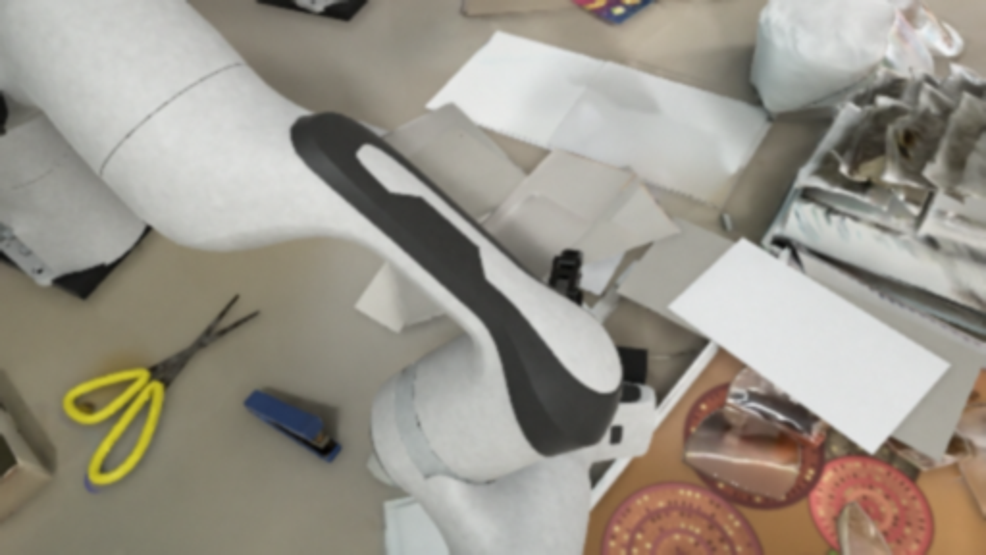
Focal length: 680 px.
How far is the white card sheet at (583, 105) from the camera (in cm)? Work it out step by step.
Real span ≈ 44.1 cm
Opposite edges: (464, 65), (748, 160)
Apparent span = √((748 − 464)² + (160 − 65)²) = 299 px
Distance = focal length × real span / apparent span = 680 × 44.1 / 299 = 100.3 cm
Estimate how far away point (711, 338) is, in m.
0.687
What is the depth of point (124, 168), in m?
0.376
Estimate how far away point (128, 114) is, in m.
0.363
